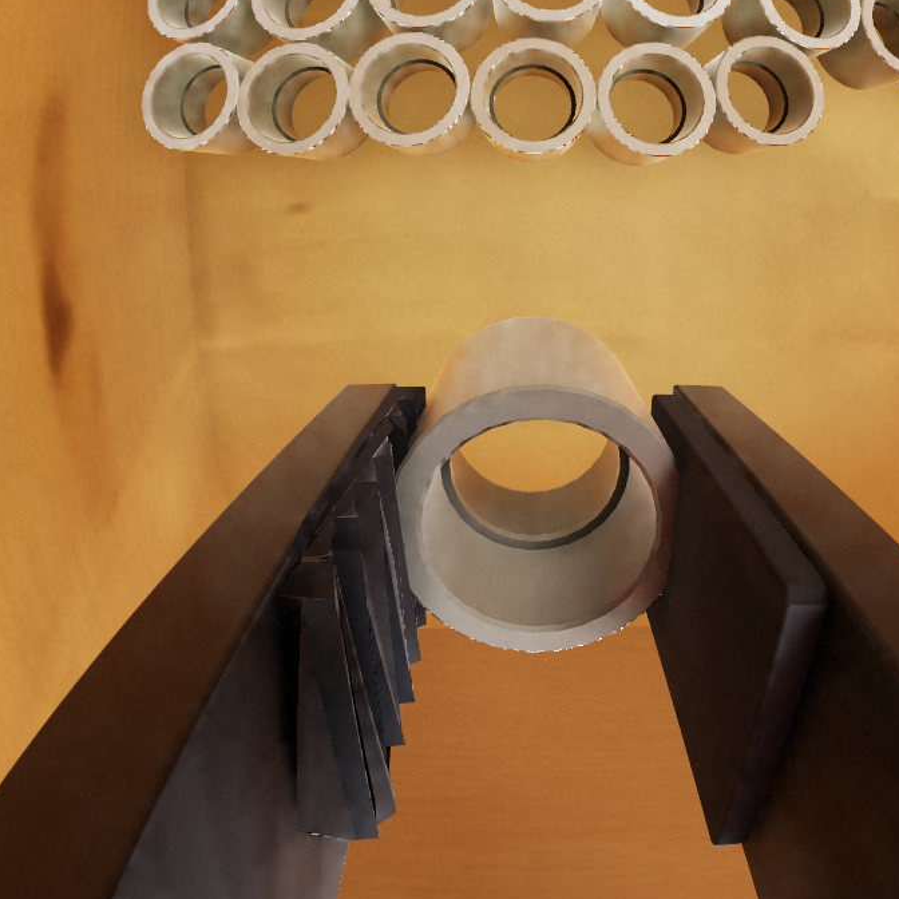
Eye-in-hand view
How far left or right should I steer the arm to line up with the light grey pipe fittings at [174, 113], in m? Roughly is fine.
left: 0.10 meters
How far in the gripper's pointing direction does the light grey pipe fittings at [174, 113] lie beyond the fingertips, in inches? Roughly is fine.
4 inches
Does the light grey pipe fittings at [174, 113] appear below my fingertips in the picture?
no
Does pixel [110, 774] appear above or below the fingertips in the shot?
below
